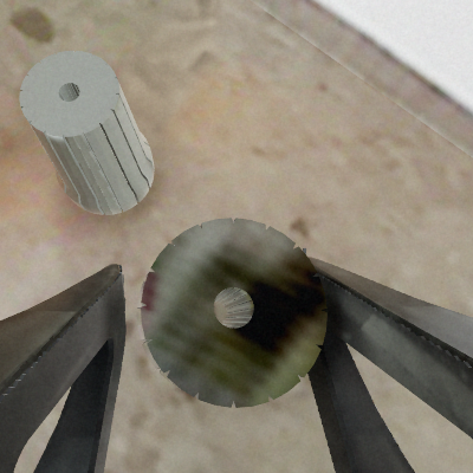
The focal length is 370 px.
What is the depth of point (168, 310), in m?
0.06
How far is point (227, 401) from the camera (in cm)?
6.1
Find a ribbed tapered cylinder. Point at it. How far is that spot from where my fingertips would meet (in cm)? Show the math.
Where the fingertips would meet: at (210, 282), depth ≈ 9.2 cm
Ribbed tapered cylinder: at (175, 293), depth ≈ 6.5 cm
Ahead = object depth - fingertip depth = 6.5 - 9.2 = -2.7 cm
Right of the fingertips ≈ -0.8 cm
Down from the fingertips ≈ -0.1 cm
Total distance = √(ahead² + right² + down²) = √((-2.7)² + (-0.8)² + (-0.1)²) = 2.8 cm
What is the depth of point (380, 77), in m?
0.15
